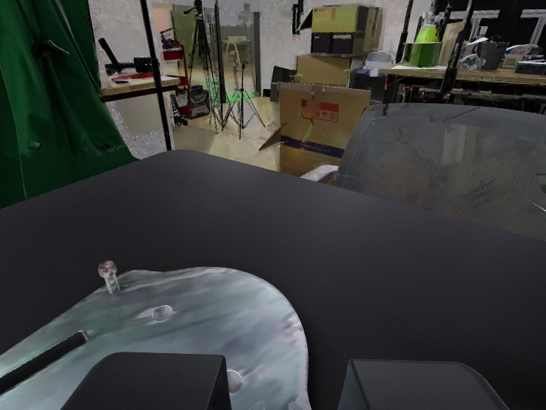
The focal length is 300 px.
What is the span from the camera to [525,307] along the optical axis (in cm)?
23.9

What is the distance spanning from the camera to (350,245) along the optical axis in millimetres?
309

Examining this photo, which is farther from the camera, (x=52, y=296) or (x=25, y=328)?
(x=52, y=296)

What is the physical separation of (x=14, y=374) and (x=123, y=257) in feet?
0.419

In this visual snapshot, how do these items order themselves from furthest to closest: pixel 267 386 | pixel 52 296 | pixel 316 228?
1. pixel 316 228
2. pixel 52 296
3. pixel 267 386

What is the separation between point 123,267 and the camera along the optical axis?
0.912 feet

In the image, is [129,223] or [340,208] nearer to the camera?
[129,223]

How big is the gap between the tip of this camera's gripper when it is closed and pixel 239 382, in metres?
0.033

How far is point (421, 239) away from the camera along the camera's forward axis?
0.318 meters

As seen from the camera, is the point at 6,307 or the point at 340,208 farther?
the point at 340,208

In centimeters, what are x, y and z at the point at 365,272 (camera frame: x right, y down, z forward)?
(8.5, 6.1, 27.4)

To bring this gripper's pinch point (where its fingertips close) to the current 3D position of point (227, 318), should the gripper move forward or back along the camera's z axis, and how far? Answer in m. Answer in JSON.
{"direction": "forward", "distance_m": 0.064}

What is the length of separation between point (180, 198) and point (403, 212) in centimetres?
28.4

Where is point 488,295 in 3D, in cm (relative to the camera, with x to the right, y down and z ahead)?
(17.9, 7.5, 25.0)

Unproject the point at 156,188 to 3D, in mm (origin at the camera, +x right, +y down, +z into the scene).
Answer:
(-163, -22, 420)

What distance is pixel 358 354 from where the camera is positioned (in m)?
0.203

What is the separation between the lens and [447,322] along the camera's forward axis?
0.226 m

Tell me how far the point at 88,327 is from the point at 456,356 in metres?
0.245

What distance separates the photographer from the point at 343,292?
252mm

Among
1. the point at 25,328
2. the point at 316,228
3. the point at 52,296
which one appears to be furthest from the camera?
the point at 316,228

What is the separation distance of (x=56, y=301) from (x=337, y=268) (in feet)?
0.781

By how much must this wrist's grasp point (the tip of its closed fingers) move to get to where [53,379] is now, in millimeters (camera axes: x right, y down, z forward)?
(-122, 2, 28)

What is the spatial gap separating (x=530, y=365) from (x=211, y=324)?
0.694 ft

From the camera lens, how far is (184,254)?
29.5cm

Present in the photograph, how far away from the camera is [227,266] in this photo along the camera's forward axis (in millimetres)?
280

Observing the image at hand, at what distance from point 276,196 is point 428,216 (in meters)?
0.189

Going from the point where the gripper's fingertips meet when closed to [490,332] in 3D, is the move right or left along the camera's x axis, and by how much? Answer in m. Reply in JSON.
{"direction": "right", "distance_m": 0.158}
